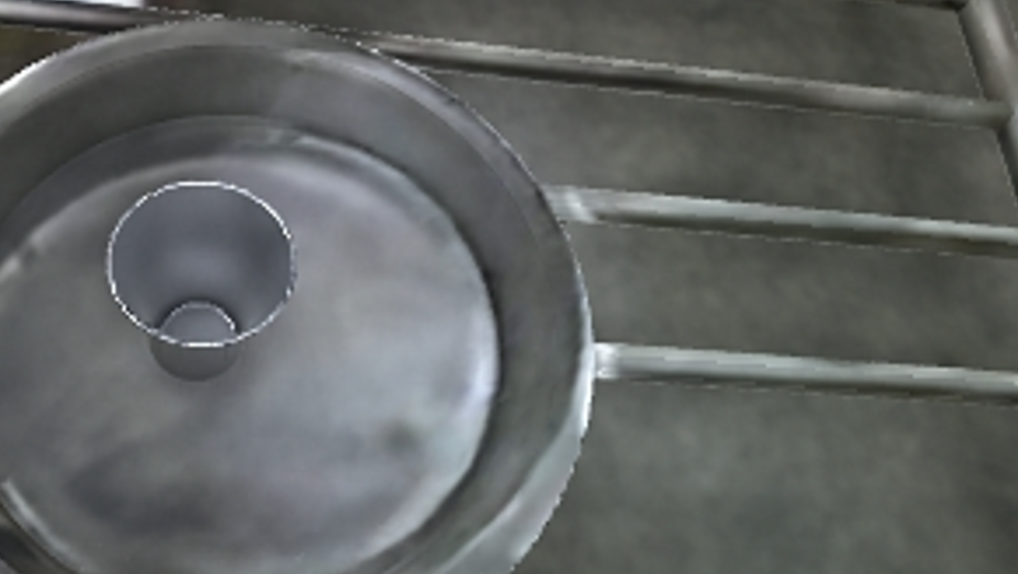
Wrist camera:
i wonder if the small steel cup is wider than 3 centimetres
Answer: yes
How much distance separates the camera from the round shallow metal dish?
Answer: roughly 40.3 centimetres
